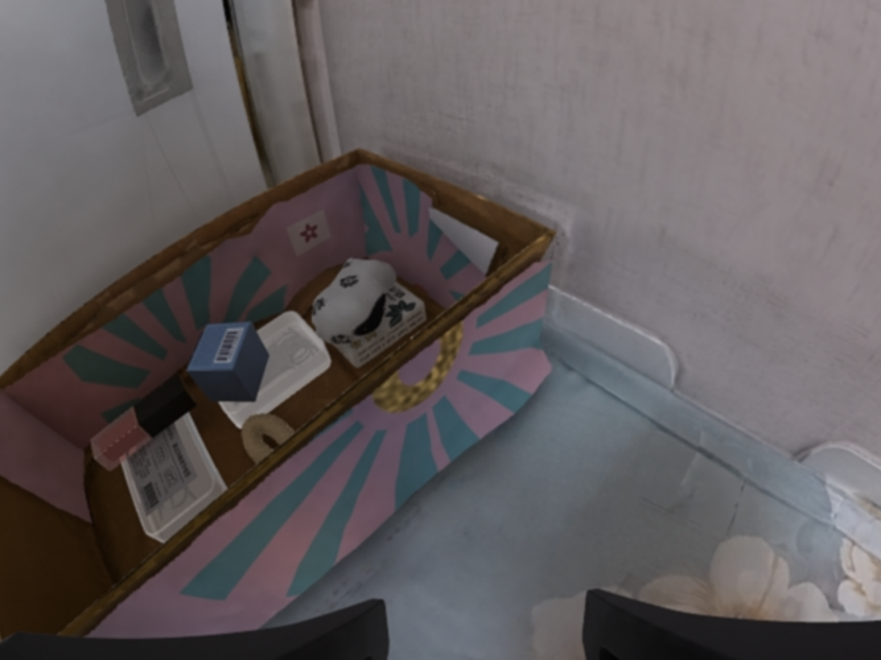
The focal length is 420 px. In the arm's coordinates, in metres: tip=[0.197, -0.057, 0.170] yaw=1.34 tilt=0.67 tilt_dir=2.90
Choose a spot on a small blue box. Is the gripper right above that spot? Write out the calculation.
Small blue box: at (223, 363)
Where the gripper would land: (484, 634)
Error right in the picture ≈ -0.146 m
Error up in the picture ≈ 0.119 m
Picture right, in the arm's axes = (cos(yaw), sin(yaw)) = (cos(1.34), sin(1.34)) = (0.229, 0.973)
Picture up, in the arm's axes = (-sin(yaw), cos(yaw)) = (-0.973, 0.229)
Move = error right × picture right + error up × picture up = -0.146 × (0.229, 0.973) + 0.119 × (-0.973, 0.229) = (-0.149, -0.115) m
Goal = tip + move = (0.197, -0.057) + (-0.149, -0.115) = (0.048, -0.172) m
Length of the move = √((-0.149)² + (-0.115)²) = 0.188 m
Lined up (within 0.02 m)? 0.188 ≥ 0.02, so no
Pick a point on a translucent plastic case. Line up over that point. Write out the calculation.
Translucent plastic case: at (300, 341)
Where the gripper would land: (484, 634)
Error right in the picture ≈ -0.122 m
Error up in the picture ≈ 0.164 m
Picture right, in the arm's axes = (cos(yaw), sin(yaw)) = (cos(1.34), sin(1.34)) = (0.229, 0.973)
Picture up, in the arm's axes = (-sin(yaw), cos(yaw)) = (-0.973, 0.229)
Move = error right × picture right + error up × picture up = -0.122 × (0.229, 0.973) + 0.164 × (-0.973, 0.229) = (-0.188, -0.081) m
Goal = tip + move = (0.197, -0.057) + (-0.188, -0.081) = (0.009, -0.138) m
Length of the move = √((-0.188)² + (-0.081)²) = 0.205 m
Already lined up (within 0.02 m)? 0.205 ≥ 0.02, so no
